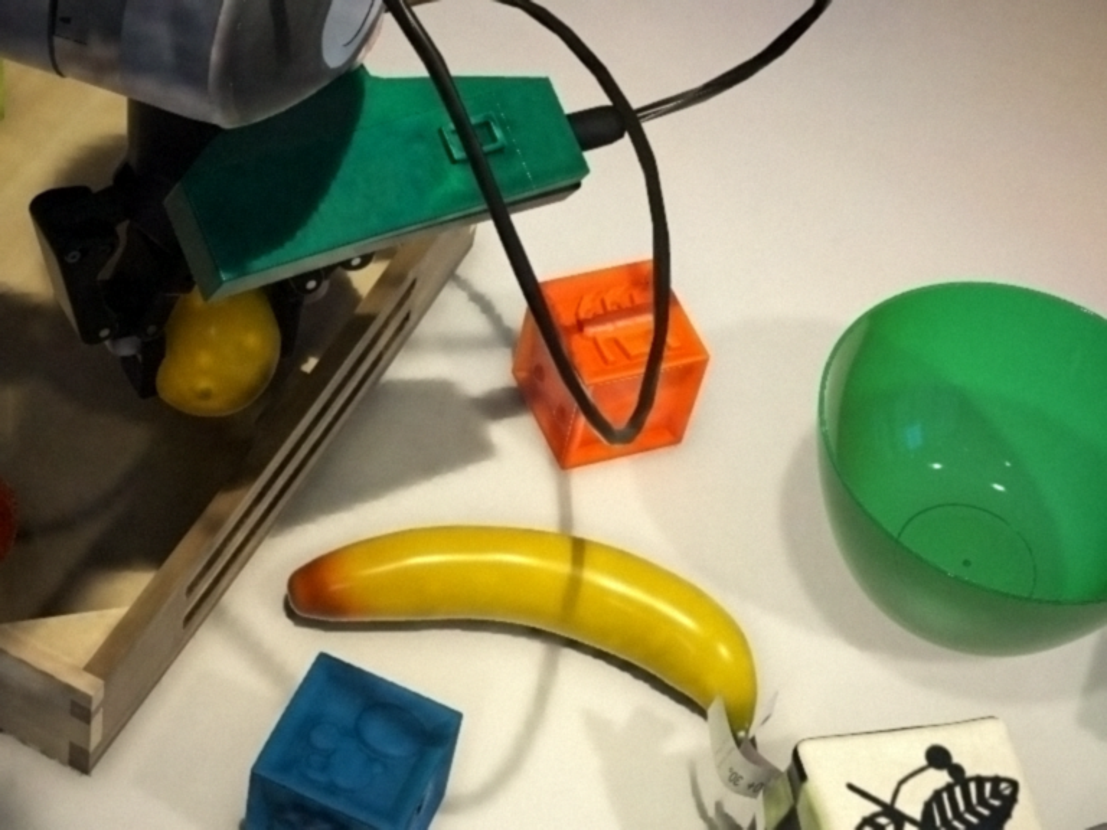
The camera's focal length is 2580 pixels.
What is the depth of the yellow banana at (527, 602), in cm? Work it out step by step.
Actual size ≈ 15.6 cm
Opposite edges: (343, 546), (755, 671)
Apparent size = sqrt((755 - 343)^2 + (671 - 546)^2) = 431 px
Distance = focal length * actual size / apparent size = 2580 * 15.6 / 431 = 93.4 cm
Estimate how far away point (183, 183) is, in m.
0.78
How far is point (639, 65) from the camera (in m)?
1.17
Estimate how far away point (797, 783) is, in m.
0.86
